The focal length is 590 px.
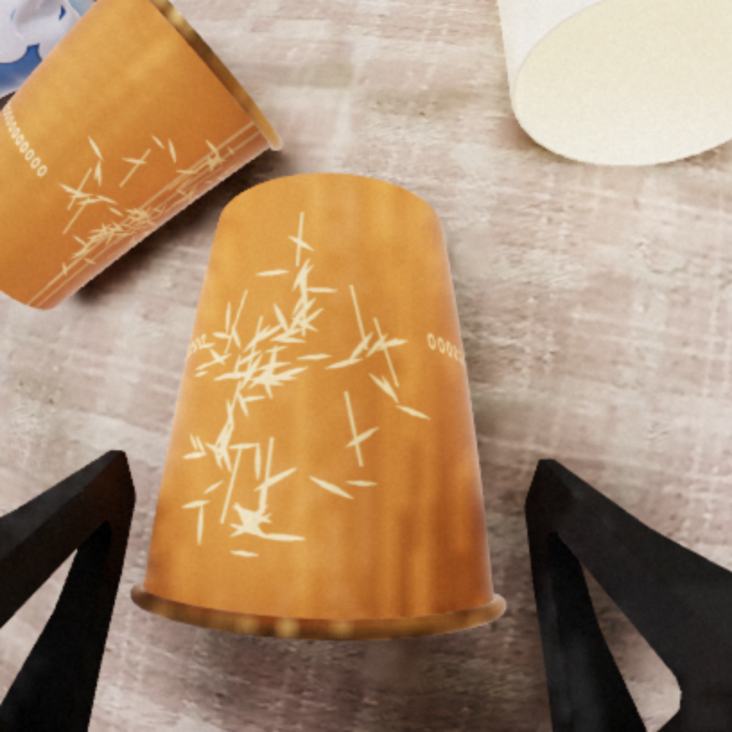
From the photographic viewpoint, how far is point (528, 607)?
139mm

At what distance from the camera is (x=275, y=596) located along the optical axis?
0.083m

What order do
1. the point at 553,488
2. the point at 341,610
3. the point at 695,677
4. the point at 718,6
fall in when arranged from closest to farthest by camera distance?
the point at 695,677 < the point at 341,610 < the point at 553,488 < the point at 718,6

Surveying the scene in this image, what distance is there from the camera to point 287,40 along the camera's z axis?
186 mm

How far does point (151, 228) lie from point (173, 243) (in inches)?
0.90

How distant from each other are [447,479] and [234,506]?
3.6cm

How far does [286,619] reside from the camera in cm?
8.0

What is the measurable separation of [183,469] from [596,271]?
0.122 metres

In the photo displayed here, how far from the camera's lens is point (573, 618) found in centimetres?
9.6

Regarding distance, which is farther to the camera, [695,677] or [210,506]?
[210,506]

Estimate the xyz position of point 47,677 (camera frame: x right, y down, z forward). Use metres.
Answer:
(-0.055, 0.058, 0.085)

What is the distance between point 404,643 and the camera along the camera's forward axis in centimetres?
14.2

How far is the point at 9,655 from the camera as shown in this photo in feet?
0.507

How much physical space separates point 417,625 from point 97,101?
12.9cm

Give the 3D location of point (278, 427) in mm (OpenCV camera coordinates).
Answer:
(-14, 10, 93)

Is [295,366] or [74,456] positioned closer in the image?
[295,366]

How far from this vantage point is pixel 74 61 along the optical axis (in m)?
0.117
